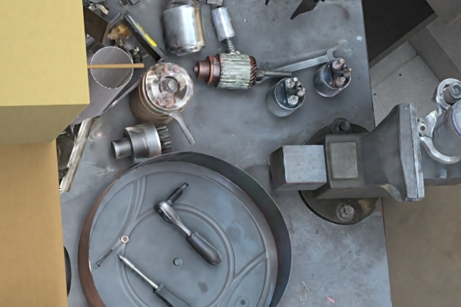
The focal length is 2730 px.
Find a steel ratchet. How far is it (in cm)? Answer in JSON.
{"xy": [174, 220], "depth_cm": 414.2}
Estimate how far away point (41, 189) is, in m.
3.511
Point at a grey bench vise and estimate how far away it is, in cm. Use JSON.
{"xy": [393, 154], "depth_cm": 412.8}
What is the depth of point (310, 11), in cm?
431.9
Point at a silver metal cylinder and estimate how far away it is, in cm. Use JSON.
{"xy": [181, 23], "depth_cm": 418.8}
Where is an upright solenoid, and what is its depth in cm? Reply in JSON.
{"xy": [278, 104], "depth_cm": 421.1}
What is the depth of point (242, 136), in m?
4.234
